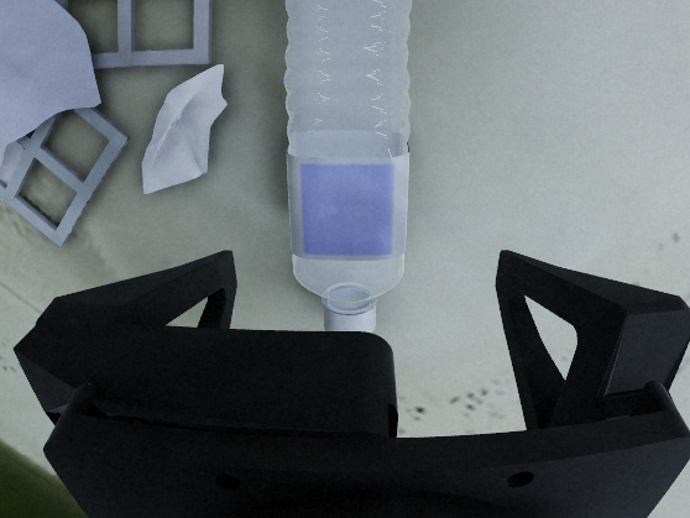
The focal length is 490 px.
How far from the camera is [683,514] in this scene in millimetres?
420

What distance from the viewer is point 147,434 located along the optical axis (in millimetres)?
63

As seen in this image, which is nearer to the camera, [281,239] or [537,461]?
[537,461]

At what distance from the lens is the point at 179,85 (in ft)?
0.73

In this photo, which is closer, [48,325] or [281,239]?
[48,325]

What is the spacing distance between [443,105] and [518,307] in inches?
4.92

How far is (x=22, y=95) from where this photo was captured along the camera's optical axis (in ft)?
0.71

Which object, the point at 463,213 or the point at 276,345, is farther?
the point at 463,213

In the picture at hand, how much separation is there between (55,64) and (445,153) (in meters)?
0.21

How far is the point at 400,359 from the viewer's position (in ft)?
1.00

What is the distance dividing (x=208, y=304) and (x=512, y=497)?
0.369 ft

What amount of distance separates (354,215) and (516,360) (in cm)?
9.2

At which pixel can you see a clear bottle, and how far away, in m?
(361,239), 0.207 m

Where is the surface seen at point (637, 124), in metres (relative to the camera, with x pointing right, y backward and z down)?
(0.162, -0.230, -0.073)

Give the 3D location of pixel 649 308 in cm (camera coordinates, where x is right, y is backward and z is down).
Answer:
(5.9, -8.2, 1.1)

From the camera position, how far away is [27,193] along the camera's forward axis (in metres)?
0.26

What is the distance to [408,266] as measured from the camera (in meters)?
0.27

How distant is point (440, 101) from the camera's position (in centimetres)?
23.1

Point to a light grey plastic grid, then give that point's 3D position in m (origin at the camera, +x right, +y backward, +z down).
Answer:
(72,179), at (-0.154, -0.244, -0.042)
